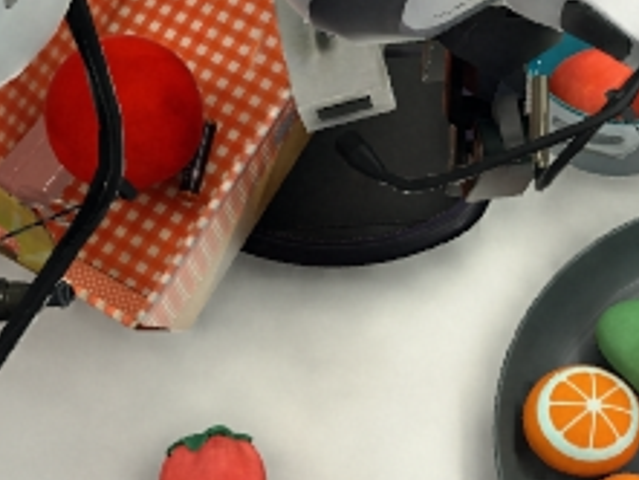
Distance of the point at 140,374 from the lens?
Approx. 1.3 m
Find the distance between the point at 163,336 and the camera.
Approx. 1.3 m
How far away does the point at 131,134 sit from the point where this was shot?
Approx. 1.3 m
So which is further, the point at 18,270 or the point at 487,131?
The point at 18,270
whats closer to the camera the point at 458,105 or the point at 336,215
The point at 458,105
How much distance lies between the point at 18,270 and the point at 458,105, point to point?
Approx. 0.3 m
